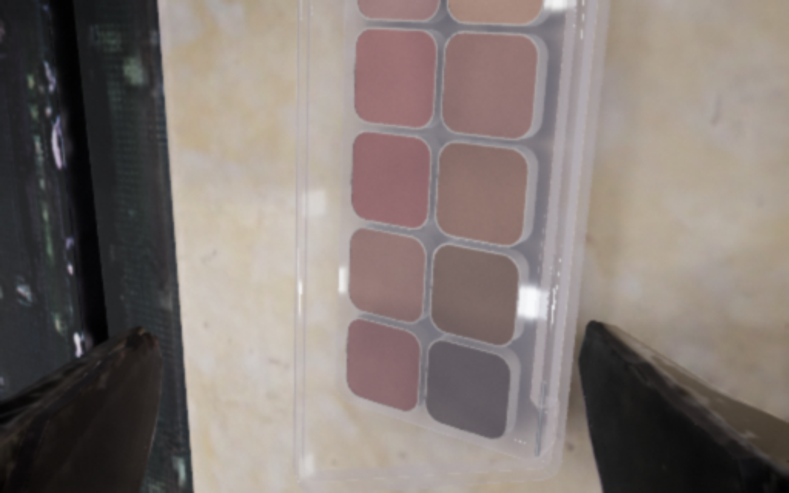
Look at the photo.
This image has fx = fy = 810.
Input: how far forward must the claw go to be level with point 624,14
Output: About 4.6 cm.
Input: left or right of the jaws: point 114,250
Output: Left.
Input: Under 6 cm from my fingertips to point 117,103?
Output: No.
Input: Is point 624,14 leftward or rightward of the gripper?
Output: Right.
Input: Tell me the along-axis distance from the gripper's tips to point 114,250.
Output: About 6.6 cm.
